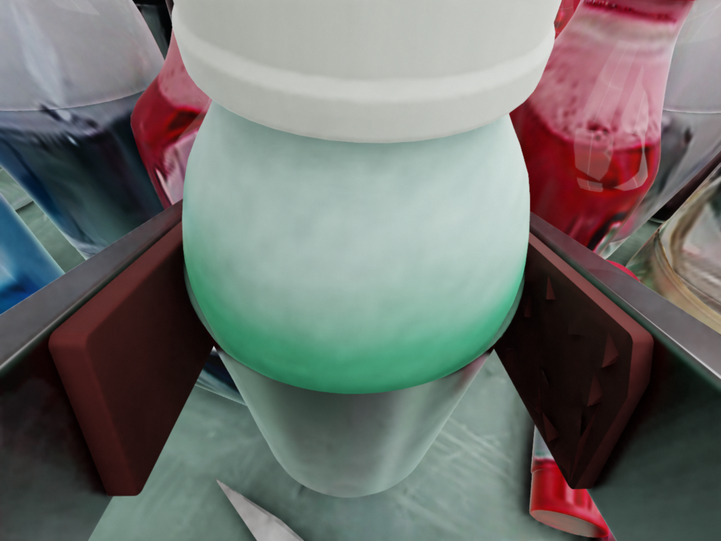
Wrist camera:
depth order point column 515, row 484 vs point column 642, row 159 - farther = point column 515, row 484
nearer of point column 664, row 26 and point column 472, row 496 = point column 664, row 26
shallower of point column 76, row 122 and point column 8, row 276 = point column 76, row 122
the scissors at column 266, row 530 z-depth = 136 mm
